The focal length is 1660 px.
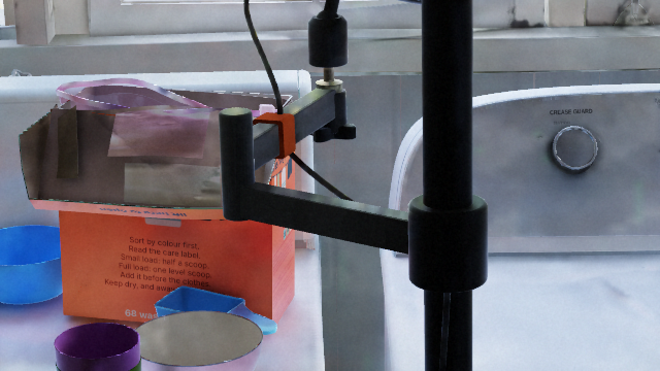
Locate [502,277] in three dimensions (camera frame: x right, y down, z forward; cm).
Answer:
(18.8, 10.0, 181.0)

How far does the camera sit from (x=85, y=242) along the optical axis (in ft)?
5.516

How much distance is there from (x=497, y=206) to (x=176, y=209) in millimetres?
453

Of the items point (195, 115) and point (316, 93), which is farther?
point (195, 115)

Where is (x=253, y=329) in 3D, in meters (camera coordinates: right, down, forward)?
(-0.071, 0.134, 1.546)

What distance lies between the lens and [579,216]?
6.115ft

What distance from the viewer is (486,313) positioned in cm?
171.8

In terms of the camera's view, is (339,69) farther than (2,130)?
Yes

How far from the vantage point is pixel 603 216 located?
186.4 cm

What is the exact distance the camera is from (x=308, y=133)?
46.08 inches

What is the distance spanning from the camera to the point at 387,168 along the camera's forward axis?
2138 millimetres

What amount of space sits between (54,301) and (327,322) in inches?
21.35

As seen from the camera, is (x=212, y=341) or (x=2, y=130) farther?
(x=2, y=130)

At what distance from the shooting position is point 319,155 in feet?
6.989

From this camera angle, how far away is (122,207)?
1569 millimetres

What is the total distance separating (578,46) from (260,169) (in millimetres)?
651

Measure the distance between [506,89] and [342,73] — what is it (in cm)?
20.8
